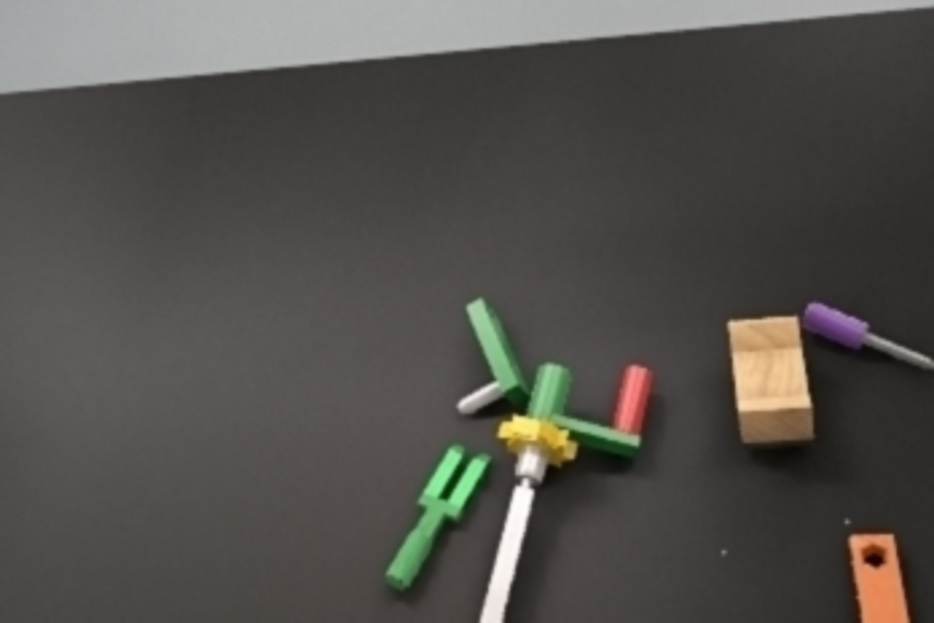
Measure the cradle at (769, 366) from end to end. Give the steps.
True size ≈ 6.5 cm
Opposite edges: (764, 320), (778, 445)
Size in pixels = √((778 - 764)² + (445 - 320)²) = 126 px
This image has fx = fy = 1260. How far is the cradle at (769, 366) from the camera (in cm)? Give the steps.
Depth = focal length × true size / size in pixels = 1260 × 6.5 / 126 = 65.0 cm
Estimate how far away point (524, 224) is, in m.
0.806
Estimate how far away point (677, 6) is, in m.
2.063
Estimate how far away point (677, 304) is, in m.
0.735
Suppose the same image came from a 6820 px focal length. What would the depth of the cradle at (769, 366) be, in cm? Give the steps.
Depth = focal length × true size / size in pixels = 6820 × 6.5 / 126 = 351.8 cm
